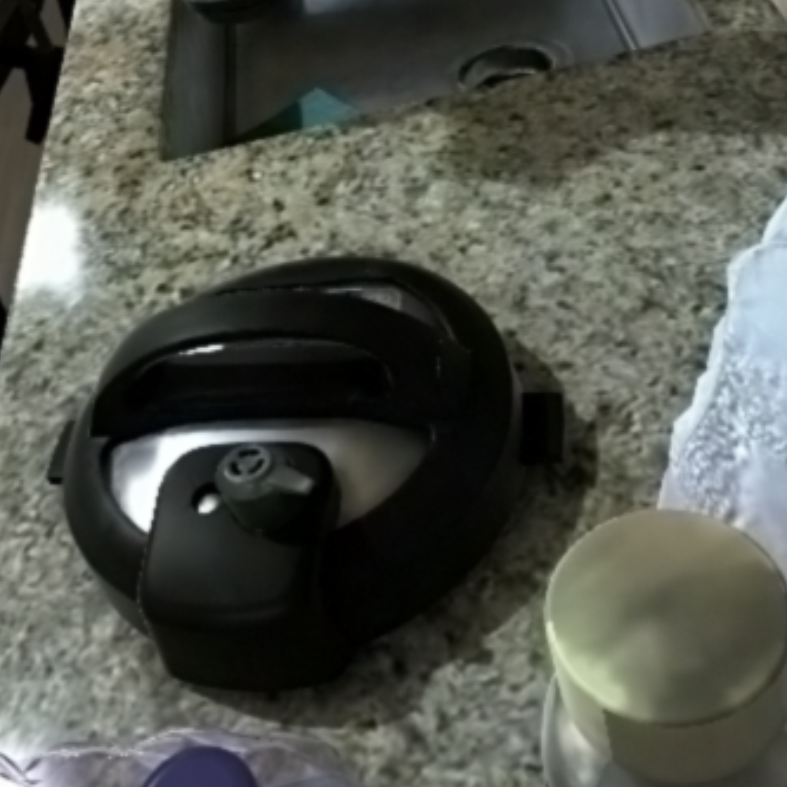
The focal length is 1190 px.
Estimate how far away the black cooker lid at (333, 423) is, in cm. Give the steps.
Actual size ≈ 21.9 cm
Opposite edges: (114, 609), (477, 302)
Size in pixels = √((477 − 114)² + (609 − 302)²) = 475 px
Distance from the camera = focal length × actual size / size in pixels = 1190 × 21.9 / 475 = 54.9 cm
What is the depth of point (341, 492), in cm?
51.7
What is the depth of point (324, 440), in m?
0.53
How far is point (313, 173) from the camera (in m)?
0.79
